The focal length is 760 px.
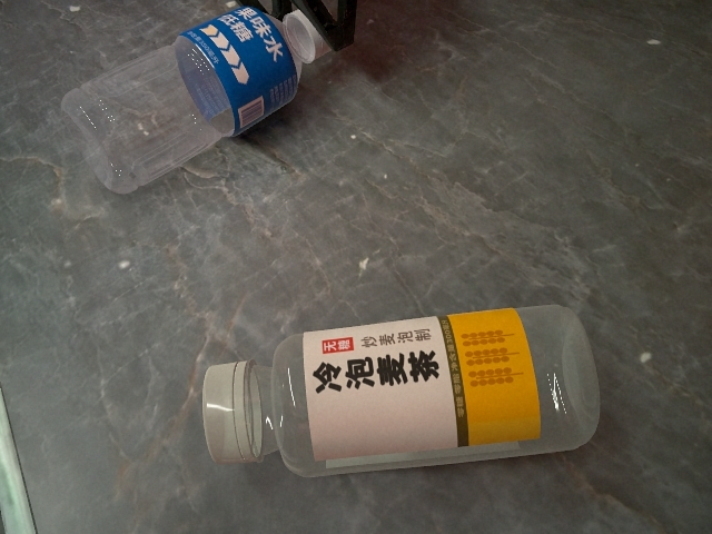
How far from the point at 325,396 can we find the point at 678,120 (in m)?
0.278

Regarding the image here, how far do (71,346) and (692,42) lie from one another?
403 mm

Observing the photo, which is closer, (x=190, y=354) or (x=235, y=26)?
(x=190, y=354)

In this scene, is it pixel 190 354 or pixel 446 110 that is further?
pixel 446 110

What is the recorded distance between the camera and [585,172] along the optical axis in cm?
40.9

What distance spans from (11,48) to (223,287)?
10.83 inches

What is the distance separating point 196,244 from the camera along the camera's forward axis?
0.399m

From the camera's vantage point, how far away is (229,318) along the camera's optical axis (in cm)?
36.8

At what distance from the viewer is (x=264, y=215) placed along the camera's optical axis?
1.339 ft

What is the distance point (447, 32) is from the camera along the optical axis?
495 millimetres

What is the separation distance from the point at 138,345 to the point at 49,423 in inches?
2.04

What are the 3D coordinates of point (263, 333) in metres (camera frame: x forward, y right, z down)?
(0.361, -0.044, 0.032)

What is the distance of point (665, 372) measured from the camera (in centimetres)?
33.2

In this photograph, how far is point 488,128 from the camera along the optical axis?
0.436m

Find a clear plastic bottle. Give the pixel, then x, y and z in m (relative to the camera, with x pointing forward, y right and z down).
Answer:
(130, 134), at (0.384, -0.115, -0.068)

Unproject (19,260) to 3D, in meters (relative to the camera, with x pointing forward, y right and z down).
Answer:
(0.402, -0.179, -0.003)

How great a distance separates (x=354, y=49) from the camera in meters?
0.492

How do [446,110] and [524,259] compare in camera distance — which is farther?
[446,110]
